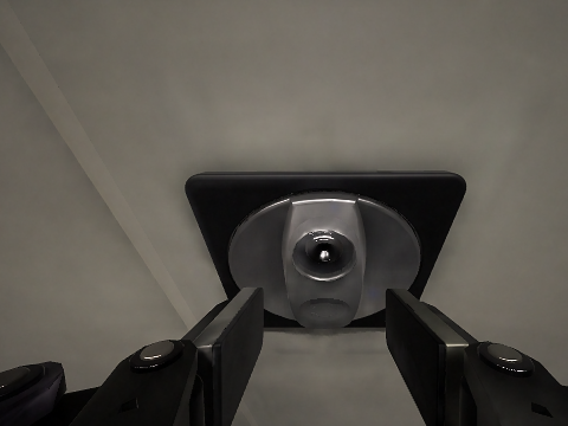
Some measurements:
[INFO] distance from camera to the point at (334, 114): 0.06 meters
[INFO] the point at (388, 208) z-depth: 0.07 meters
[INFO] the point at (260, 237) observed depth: 0.08 meters
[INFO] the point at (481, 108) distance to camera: 0.05 meters
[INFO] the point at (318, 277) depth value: 0.08 meters
